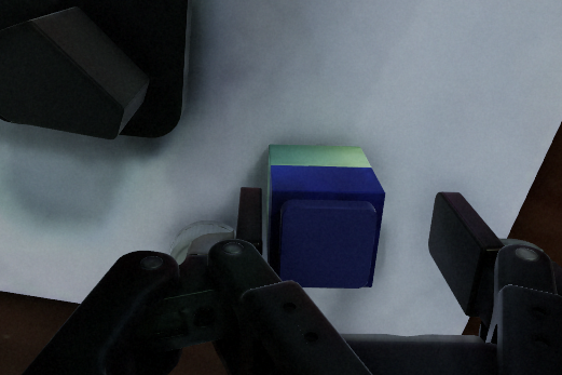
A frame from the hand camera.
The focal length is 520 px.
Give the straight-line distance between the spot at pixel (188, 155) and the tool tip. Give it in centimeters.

approx. 5.7 centimeters

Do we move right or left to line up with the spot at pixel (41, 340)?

left

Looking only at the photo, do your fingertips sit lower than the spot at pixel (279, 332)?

no

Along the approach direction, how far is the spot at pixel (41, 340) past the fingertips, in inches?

approx. 0.9 inches

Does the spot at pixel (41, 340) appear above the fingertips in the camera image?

no

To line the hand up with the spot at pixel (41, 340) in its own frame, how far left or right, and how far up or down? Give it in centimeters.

12.2 centimeters left / 7.3 centimeters down

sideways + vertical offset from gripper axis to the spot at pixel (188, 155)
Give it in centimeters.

5.3 centimeters left / 1.4 centimeters up

